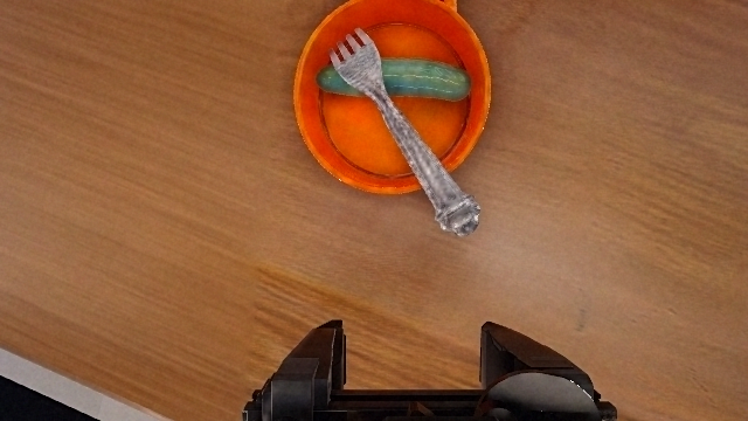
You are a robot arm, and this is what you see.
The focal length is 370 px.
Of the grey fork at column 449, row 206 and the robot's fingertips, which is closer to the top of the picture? The grey fork at column 449, row 206 is closer to the top edge than the robot's fingertips.
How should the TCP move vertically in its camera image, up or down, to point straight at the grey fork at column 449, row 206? For pointing at the grey fork, the required shift in the wrist image is up.
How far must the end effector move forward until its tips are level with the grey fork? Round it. The grey fork lies ahead of the gripper tips, along the gripper axis, by 1 inch.
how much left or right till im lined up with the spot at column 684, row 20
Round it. For the fingers to line up with the spot at column 684, row 20, the hand should shift 5 inches right.
